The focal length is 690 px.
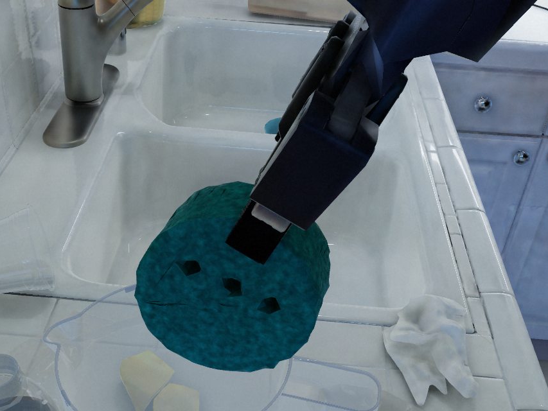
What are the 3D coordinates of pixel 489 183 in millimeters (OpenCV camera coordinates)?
(488, -49, 1574)

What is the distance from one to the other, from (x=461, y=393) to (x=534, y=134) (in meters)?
1.015

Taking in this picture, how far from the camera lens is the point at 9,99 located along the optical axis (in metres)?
0.899

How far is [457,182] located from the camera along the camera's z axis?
93.8 centimetres

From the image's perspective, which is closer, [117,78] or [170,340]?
[170,340]

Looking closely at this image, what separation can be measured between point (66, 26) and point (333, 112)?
31.81 inches

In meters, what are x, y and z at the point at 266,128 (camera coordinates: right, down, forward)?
(-0.014, -0.148, 1.323)

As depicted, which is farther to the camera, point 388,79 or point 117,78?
point 117,78

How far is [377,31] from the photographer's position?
0.239 meters

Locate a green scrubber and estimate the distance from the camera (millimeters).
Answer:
[225,289], 334 millimeters

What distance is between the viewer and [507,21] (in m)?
0.249

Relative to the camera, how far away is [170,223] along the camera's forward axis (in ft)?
1.089

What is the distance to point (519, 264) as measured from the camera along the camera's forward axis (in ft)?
5.581

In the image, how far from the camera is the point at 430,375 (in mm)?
645

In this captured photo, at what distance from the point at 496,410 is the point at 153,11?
96.7cm

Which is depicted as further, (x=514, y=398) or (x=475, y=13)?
(x=514, y=398)

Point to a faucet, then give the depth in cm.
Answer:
[82, 34], 95.6 cm

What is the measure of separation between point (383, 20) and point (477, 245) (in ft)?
2.083

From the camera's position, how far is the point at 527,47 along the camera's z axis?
135.9 cm

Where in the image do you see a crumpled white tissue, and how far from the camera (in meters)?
[442,338], 0.657 meters
